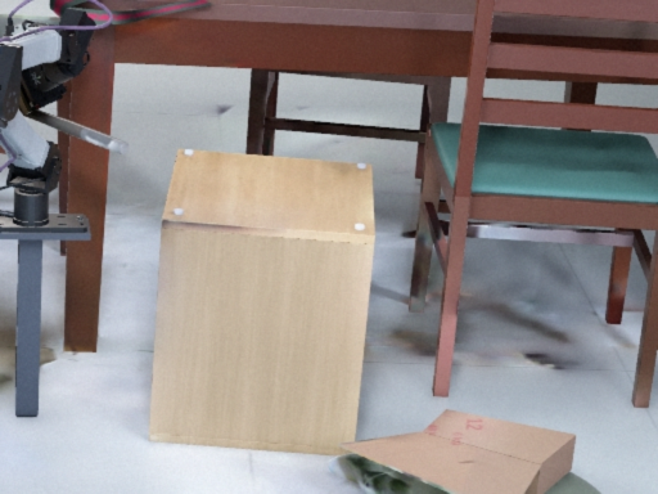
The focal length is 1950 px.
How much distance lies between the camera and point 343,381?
3.53 meters

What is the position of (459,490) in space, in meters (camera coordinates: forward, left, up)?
(3.262, -0.218, -0.407)

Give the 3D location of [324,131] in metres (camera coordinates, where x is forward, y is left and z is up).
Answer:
(4.589, 0.011, 0.270)

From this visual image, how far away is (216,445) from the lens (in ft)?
11.74

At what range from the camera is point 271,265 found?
3451mm

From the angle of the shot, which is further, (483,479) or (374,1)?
(374,1)

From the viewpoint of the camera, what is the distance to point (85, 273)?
3852 mm

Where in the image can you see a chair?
(460, 161)

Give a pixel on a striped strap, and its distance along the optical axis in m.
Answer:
(125, 14), 3.620 m

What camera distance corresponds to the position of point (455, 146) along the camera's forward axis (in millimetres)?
3918

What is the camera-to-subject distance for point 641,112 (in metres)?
3.64

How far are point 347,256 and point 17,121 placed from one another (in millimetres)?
621

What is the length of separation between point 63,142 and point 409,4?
0.93m

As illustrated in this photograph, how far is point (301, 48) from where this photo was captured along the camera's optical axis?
3.73 meters

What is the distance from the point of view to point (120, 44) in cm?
368.7

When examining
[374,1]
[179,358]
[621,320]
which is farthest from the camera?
[621,320]

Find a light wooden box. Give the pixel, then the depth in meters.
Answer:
(229, 306), 3.479 meters

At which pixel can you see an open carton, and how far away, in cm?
(495, 458), 336.0 cm

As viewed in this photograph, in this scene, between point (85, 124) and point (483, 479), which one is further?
point (85, 124)

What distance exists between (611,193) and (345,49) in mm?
579

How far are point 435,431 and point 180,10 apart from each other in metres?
0.92
